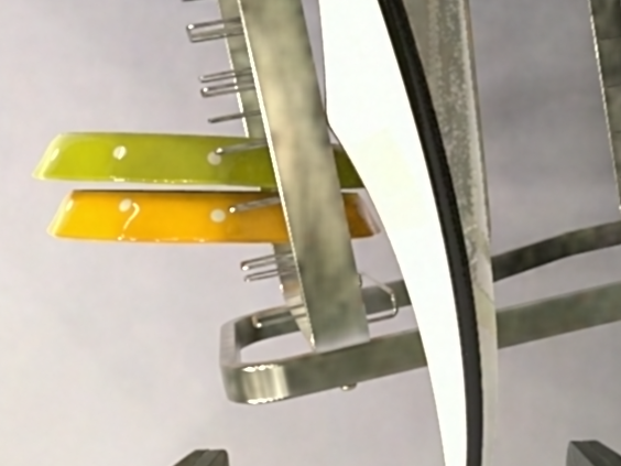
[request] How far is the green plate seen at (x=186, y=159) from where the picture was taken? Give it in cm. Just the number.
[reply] 48
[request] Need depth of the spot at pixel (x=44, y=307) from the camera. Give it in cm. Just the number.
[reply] 84
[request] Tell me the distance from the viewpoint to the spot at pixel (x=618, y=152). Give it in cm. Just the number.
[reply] 75
